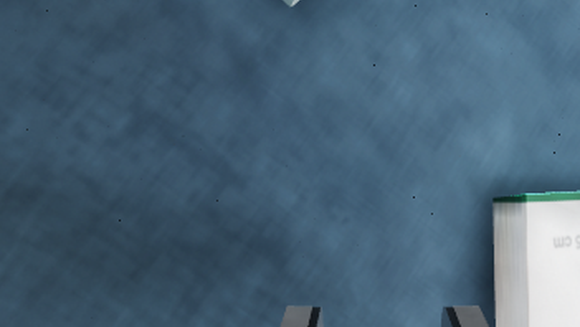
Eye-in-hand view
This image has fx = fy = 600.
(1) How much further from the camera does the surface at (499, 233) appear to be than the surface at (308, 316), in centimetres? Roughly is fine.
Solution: 9
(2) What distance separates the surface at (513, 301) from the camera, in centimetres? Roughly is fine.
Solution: 19
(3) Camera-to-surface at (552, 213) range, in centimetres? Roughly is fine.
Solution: 18
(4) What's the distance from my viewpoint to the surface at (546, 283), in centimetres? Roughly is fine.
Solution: 18
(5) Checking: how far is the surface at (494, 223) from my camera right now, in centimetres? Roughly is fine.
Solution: 21
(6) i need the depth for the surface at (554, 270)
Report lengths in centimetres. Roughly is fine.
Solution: 18
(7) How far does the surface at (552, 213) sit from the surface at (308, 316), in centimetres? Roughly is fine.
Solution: 11
